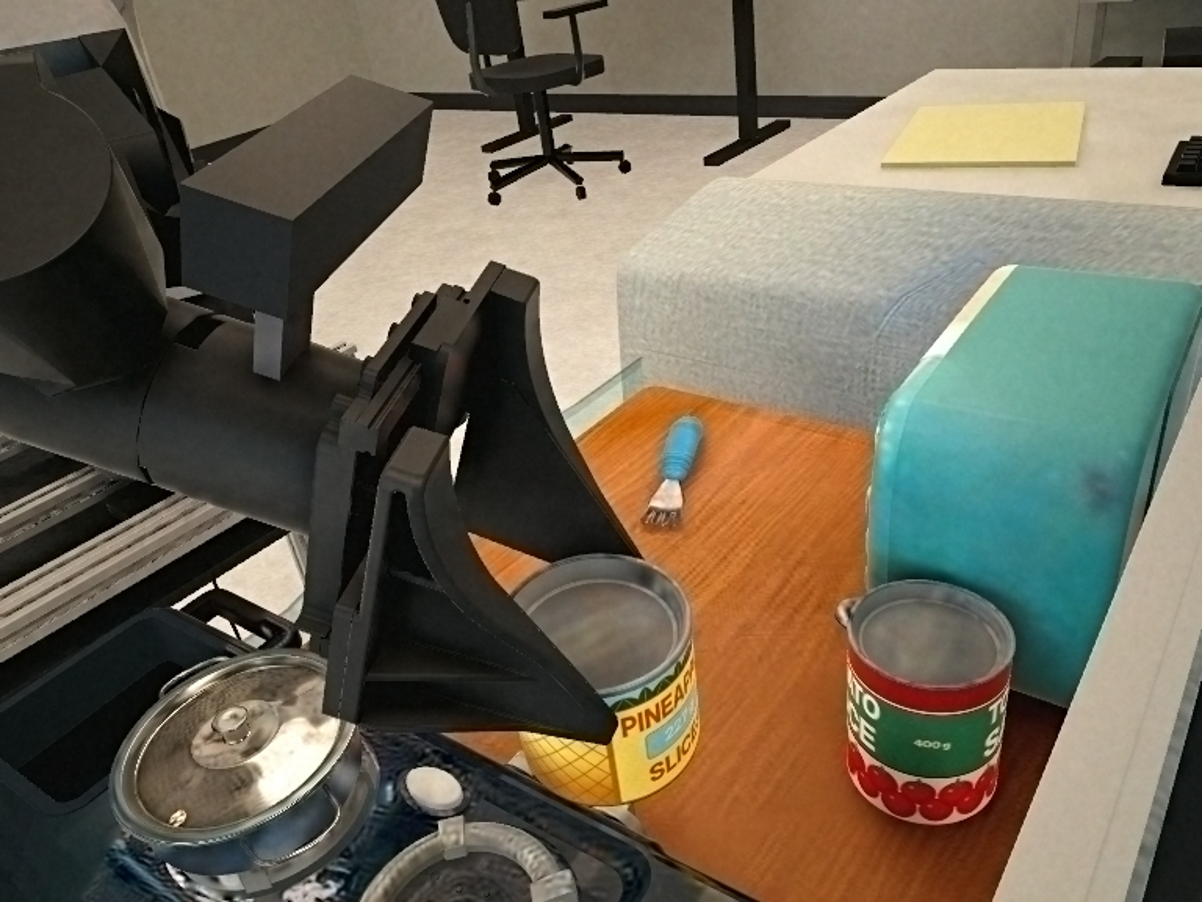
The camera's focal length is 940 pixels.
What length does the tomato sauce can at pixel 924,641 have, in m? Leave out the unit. 0.103
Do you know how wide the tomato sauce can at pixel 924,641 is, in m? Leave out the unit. 0.065
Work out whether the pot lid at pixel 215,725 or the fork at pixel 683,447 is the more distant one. fork
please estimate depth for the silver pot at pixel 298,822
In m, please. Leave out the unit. 0.359
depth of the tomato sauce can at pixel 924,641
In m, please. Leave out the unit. 0.392
